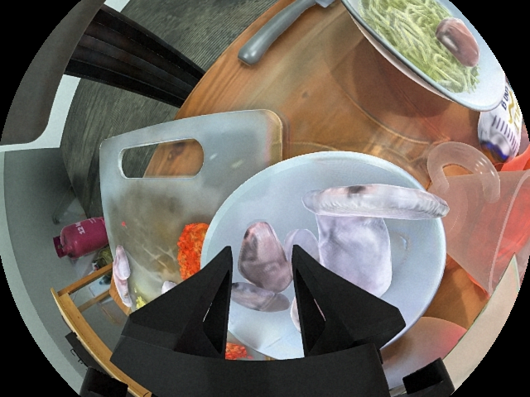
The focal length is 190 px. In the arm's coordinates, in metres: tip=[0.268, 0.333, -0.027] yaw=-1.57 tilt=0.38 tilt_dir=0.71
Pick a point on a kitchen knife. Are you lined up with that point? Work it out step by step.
Kitchen knife: pixel (286, 17)
Going straight down, the gripper lands at: (269, 240)
Error right in the image ≈ 0.016 m
Error up in the image ≈ 0.190 m
Image right, in the arm's axes = (cos(yaw), sin(yaw)) = (cos(-1.57), sin(-1.57)) = (0.001, -1.000)
Image up, in the arm's axes = (-sin(yaw), cos(yaw)) = (1.000, 0.001)
Move = error right × image right + error up × image up = 0.016 × (0.001, -1.000) + 0.190 × (1.000, 0.001) = (0.190, -0.016) m
New position = tip + move = (0.268, 0.333) + (0.190, -0.016) = (0.458, 0.317) m
Distance to move = √(0.190² + (-0.016)²) = 0.191 m
Lined up (within 0.02 m)? 0.191 ≥ 0.02, so no
